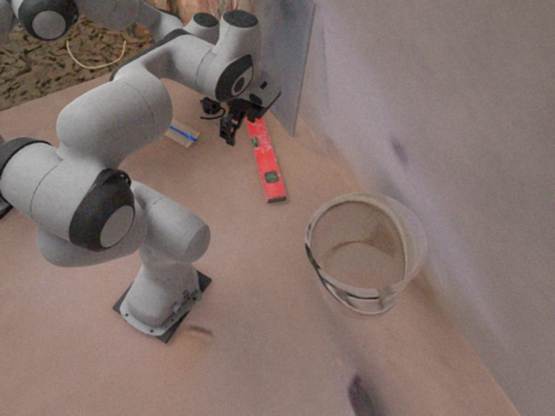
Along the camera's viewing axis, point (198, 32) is 1.32 m out.
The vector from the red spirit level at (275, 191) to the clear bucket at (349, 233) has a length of 0.26 m.
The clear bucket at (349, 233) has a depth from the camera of 1.37 m.
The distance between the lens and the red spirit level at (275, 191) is 1.46 m.
